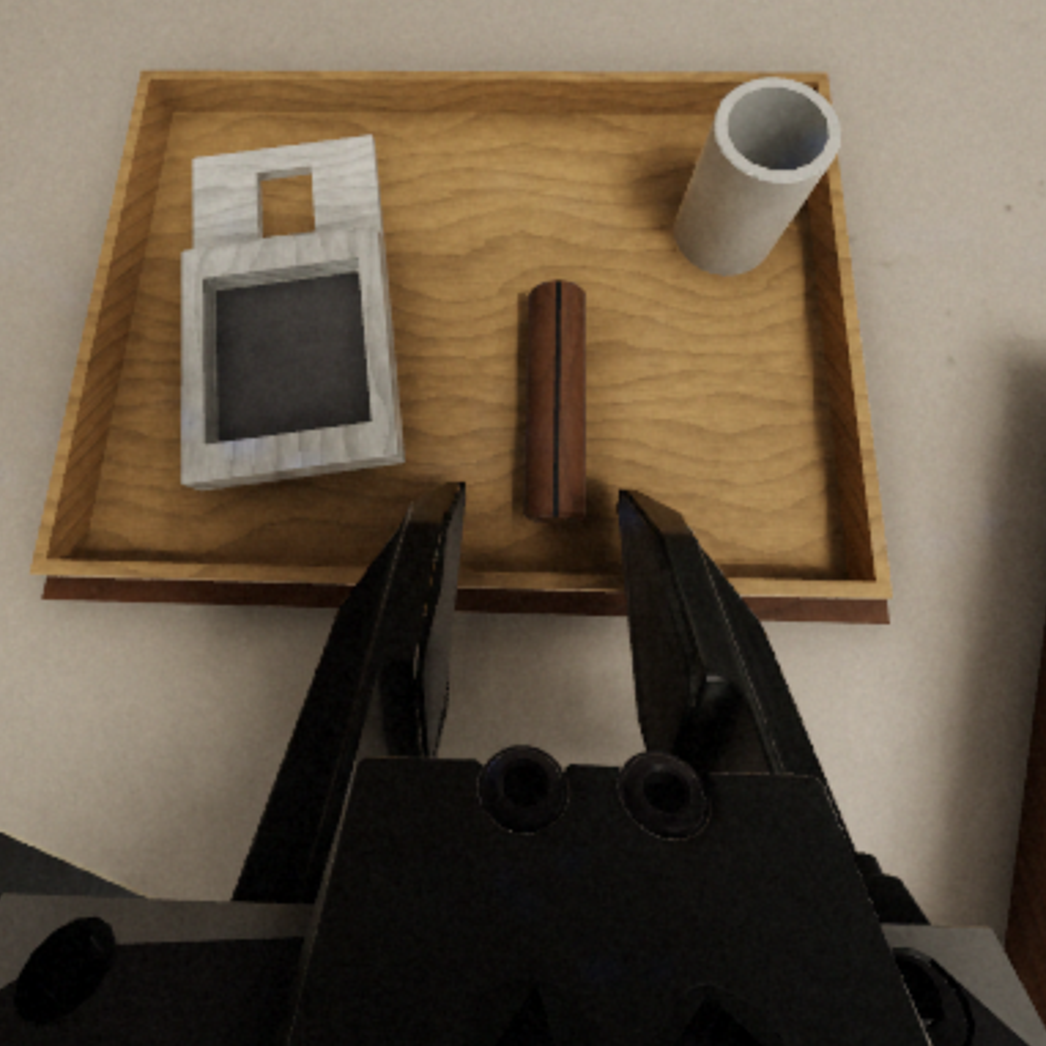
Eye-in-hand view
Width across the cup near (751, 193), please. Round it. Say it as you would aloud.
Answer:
two centimetres
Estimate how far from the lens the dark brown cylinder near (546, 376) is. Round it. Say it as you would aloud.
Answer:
thirteen centimetres
